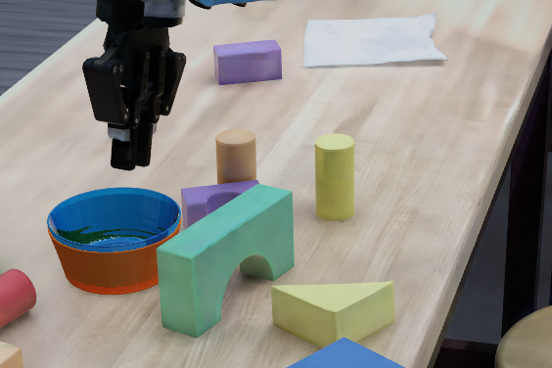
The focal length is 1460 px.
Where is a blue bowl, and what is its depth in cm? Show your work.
Pixel: (152, 222)
Edge pixels: (48, 225), (180, 213)
Size in pixels = sqrt((180 - 48)^2 + (225 - 213)^2) = 133 px
Actual size ≈ 11.9 cm
Distance from the camera = focal length * actual size / size in pixels = 1460 * 11.9 / 133 = 130.6 cm
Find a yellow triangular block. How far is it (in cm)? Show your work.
Pixel: (300, 311)
Edge pixels: (272, 317), (395, 313)
Size in pixels = sqrt((395 - 272)^2 + (317 - 313)^2) = 123 px
Actual size ≈ 10.4 cm
Distance from the camera = focal length * actual size / size in pixels = 1460 * 10.4 / 123 = 123.4 cm
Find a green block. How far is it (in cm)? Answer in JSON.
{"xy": [242, 233], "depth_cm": 124.3}
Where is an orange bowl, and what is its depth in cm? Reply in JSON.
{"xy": [123, 279], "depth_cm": 127.6}
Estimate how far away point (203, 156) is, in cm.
155.6
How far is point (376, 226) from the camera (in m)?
1.399
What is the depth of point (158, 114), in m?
1.292
